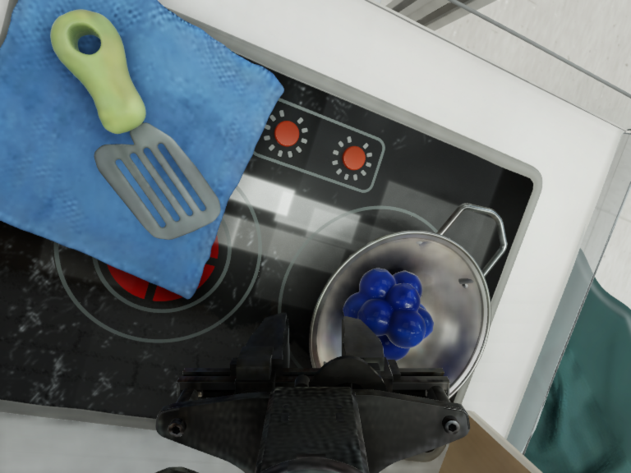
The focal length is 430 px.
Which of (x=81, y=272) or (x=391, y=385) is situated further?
(x=81, y=272)

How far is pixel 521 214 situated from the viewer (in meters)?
0.255

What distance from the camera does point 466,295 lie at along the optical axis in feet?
0.756

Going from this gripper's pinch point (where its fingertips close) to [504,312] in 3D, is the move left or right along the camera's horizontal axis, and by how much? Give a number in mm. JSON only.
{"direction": "right", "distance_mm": 119}

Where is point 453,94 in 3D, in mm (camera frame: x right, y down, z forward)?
(75, -77, 233)

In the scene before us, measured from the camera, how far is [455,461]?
0.268 m

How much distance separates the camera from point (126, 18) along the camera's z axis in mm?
171

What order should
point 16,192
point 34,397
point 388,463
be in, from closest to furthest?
point 388,463
point 16,192
point 34,397

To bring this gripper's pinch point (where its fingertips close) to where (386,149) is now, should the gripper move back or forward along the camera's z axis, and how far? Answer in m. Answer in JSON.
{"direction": "forward", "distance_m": 0.020}

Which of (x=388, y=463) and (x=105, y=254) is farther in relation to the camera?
(x=105, y=254)

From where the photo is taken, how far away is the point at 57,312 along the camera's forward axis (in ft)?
0.632

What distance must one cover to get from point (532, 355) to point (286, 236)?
0.188 m

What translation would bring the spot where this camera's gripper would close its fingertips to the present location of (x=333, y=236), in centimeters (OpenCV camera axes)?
(1.0, -4.8, 2.0)

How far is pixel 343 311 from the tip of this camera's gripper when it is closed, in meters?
0.025

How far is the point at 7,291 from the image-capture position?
0.609 feet

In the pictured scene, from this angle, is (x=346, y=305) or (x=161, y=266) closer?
(x=161, y=266)

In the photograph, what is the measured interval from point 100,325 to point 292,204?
10.6 cm

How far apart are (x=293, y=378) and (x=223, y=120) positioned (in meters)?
0.114

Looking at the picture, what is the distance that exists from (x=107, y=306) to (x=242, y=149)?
96 mm

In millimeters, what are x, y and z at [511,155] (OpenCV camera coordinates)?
(114, -47, 250)

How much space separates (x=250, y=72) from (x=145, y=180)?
66 mm

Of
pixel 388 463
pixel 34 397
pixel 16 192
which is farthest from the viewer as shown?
pixel 34 397

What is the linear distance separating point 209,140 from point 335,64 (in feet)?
0.240

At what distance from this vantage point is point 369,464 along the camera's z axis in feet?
0.464

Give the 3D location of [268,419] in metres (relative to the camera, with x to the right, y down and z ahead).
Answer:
(-0.014, 0.053, 0.124)

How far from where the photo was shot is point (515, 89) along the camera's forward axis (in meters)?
0.243

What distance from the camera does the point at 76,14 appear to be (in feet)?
0.514
